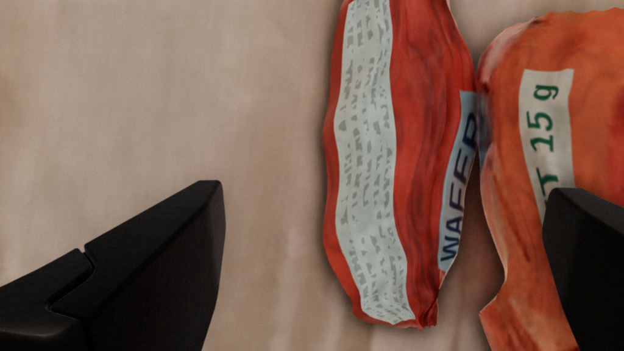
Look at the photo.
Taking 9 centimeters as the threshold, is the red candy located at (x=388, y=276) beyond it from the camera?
Yes.

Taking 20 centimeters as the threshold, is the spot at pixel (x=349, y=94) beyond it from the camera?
No.

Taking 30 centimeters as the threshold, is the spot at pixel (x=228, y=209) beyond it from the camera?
No.

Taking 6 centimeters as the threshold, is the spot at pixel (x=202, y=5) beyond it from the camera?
Yes.

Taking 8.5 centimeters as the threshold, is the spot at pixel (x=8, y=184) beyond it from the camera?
Yes.

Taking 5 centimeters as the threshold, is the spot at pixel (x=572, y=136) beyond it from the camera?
Yes.

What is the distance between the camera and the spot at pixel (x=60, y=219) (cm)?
About 15.1 centimeters.

